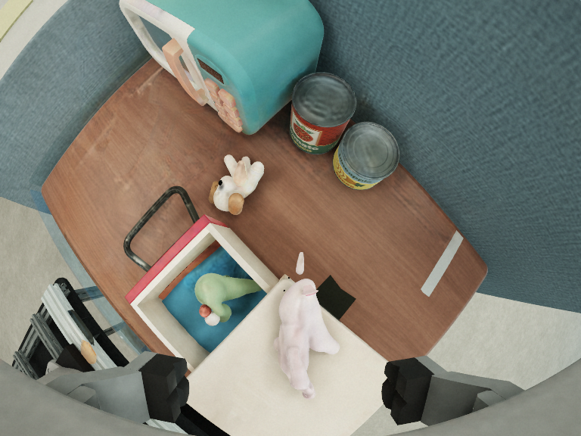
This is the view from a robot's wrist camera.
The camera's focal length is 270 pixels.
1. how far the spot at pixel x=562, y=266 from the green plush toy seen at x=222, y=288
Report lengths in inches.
13.5 inches
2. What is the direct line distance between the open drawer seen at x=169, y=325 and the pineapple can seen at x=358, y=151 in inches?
10.2 inches
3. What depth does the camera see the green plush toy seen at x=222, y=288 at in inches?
8.4 inches
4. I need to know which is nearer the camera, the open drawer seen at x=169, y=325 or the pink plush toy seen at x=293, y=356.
the pink plush toy
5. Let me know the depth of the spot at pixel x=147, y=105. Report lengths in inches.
12.4 inches
